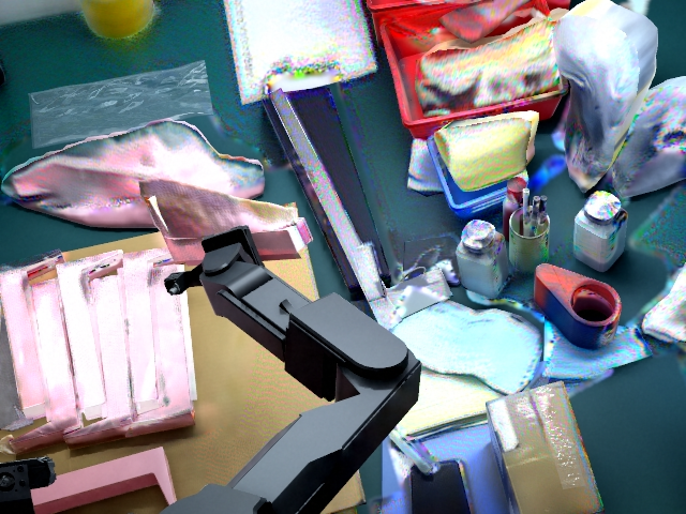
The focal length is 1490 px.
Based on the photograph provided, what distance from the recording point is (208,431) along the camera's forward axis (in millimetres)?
2266

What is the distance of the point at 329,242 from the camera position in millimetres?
2513

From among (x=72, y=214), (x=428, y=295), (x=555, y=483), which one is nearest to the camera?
(x=555, y=483)

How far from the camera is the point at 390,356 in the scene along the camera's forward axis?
72.19 inches

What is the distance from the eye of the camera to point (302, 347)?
1.892 m

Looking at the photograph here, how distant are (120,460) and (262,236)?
1.294ft

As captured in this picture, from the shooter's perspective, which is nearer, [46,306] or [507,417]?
[507,417]

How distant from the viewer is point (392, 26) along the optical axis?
2.712 m

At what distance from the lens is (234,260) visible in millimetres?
2076

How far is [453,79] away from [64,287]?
79.2 centimetres

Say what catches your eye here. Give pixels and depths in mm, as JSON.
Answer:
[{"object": "pale yellow block", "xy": [509, 146], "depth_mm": 2508}, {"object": "long flat black case", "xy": [331, 156], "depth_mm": 2613}]

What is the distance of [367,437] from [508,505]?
533 millimetres

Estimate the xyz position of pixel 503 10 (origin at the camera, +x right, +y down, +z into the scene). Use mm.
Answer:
(290, -447, 2701)

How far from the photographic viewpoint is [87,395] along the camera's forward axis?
227.5 centimetres

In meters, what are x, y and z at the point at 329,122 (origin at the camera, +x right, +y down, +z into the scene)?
(-0.024, -0.239, 2.655)

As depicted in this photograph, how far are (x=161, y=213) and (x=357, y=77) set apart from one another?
0.597 meters

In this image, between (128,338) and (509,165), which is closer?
(128,338)

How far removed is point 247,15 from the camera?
2.865 metres
